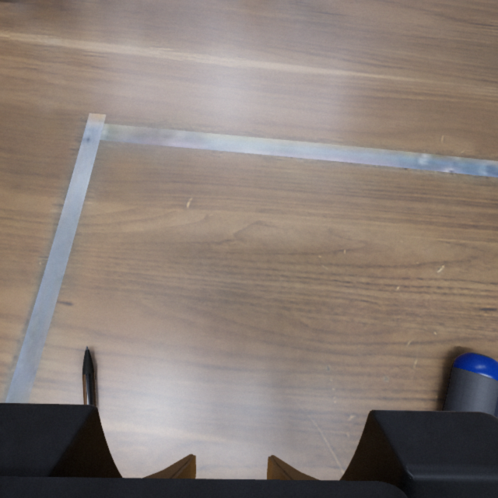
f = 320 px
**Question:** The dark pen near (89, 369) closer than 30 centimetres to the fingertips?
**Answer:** yes

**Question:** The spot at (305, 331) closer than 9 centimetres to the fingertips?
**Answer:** no

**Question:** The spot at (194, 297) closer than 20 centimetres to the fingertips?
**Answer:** yes

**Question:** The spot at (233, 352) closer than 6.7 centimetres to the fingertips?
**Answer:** no

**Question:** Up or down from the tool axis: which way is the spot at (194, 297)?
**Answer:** up

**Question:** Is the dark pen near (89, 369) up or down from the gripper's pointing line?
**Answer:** down

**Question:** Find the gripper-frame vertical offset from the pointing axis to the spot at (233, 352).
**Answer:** 2.2 centimetres down

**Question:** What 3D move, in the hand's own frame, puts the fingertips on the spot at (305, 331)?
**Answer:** 5.5 centimetres to the right, 1.1 centimetres down, 12.2 centimetres forward

